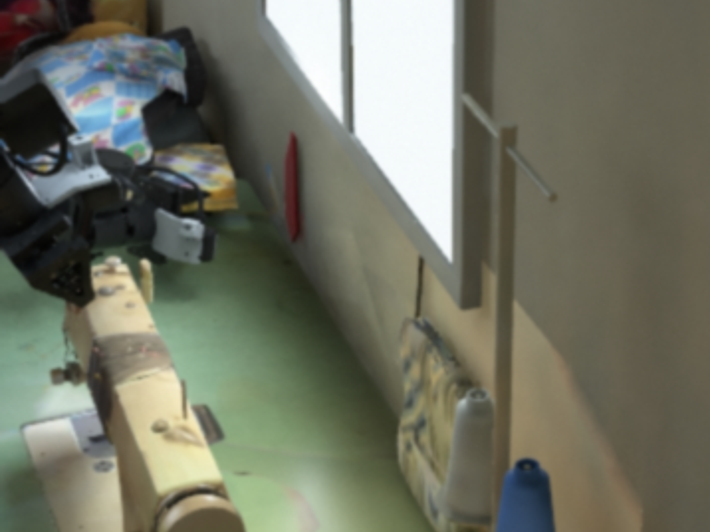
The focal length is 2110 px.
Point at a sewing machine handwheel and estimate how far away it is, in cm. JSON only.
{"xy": [215, 529], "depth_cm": 196.3}
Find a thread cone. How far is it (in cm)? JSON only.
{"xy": [526, 513], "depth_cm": 184.3}
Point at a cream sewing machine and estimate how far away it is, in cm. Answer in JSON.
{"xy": [127, 461], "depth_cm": 206.8}
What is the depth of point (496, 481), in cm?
191.3
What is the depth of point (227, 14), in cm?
290.4
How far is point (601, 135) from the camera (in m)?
1.79
